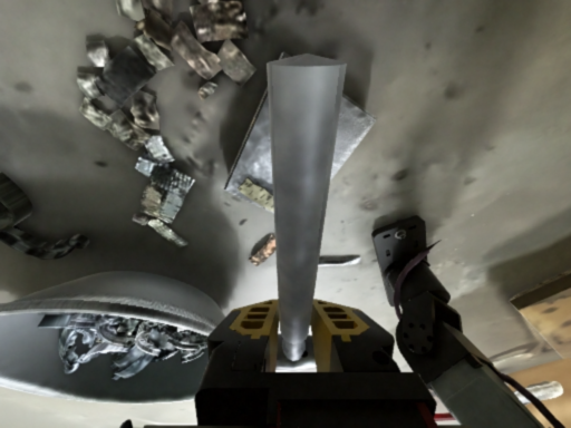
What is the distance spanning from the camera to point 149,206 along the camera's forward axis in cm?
25.4

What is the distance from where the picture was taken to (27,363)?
1.051 feet

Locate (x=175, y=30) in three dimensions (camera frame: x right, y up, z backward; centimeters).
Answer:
(-8.5, 14.3, -16.9)

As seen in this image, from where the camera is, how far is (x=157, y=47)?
0.17 metres

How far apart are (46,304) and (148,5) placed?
0.855 feet

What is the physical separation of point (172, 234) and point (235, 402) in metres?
0.25

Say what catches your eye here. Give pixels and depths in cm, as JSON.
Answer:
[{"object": "bent metal scrap", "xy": [59, 322], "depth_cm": 30.8}, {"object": "loose fragment", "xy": [231, 57], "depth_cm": 18.0}]

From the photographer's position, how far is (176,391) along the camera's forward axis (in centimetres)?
41.2

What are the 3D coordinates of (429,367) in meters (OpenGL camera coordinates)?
(0.158, -0.168, -0.238)

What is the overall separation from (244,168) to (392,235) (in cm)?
22.1

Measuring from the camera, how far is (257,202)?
0.22 meters

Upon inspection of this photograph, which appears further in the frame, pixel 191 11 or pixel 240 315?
pixel 191 11

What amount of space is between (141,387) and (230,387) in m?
0.51

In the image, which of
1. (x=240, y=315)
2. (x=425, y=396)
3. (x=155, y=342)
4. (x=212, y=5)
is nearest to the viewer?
(x=425, y=396)

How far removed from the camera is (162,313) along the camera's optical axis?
8.57 inches

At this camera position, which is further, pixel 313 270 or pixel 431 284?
pixel 431 284

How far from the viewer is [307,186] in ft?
0.23

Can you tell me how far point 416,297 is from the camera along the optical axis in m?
0.28
